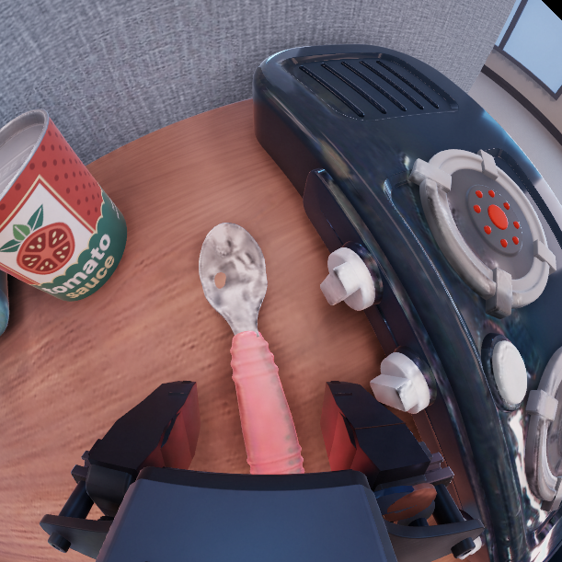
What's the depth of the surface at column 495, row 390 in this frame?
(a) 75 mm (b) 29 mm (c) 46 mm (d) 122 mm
(a) 75 mm
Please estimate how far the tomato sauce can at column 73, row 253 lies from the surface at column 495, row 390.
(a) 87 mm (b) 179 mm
(b) 179 mm
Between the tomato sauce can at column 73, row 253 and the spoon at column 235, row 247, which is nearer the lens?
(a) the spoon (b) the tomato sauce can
(b) the tomato sauce can
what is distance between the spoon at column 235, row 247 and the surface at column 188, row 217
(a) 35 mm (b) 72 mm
(a) 35 mm
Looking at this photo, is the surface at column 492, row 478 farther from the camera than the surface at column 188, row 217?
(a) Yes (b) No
(b) No
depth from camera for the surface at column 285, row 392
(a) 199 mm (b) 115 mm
(b) 115 mm
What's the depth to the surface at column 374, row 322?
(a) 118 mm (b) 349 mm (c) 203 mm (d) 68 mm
(a) 118 mm
